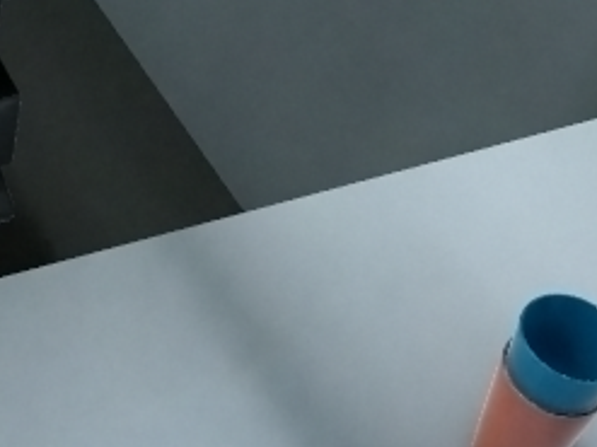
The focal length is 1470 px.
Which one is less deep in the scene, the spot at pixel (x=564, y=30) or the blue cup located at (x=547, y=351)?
blue cup located at (x=547, y=351)

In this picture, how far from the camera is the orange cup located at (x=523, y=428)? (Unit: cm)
52.3

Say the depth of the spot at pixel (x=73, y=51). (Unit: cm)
168.9

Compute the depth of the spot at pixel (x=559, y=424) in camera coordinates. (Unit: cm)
51.6

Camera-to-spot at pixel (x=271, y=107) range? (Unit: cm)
147.1

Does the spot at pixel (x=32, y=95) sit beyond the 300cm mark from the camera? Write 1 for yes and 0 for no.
0

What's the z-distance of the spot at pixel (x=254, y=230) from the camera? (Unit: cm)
61.8

